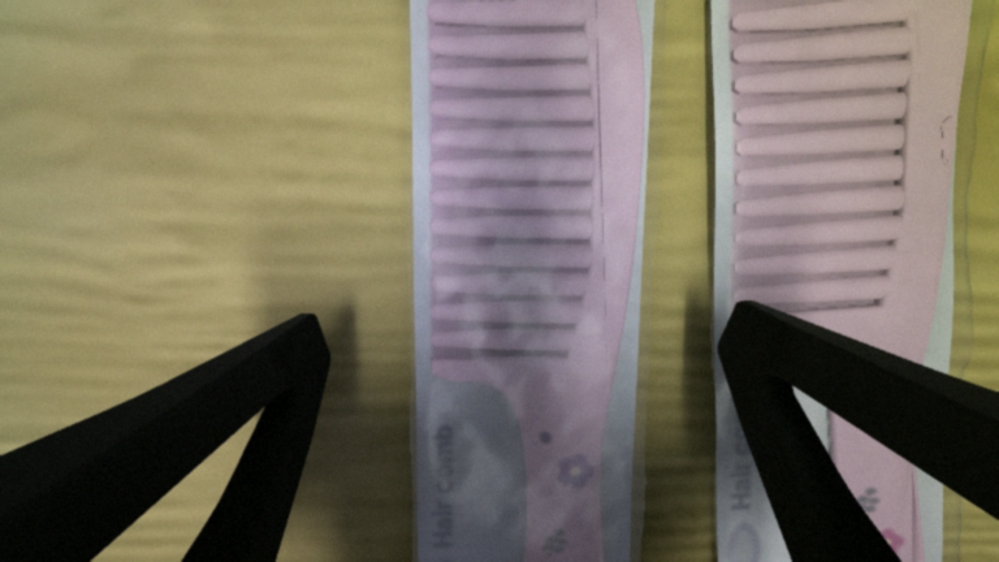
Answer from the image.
gripper advance to level with pixel (946,121): 0.033 meters
pixel (946,121) side relative to gripper (left/right): right
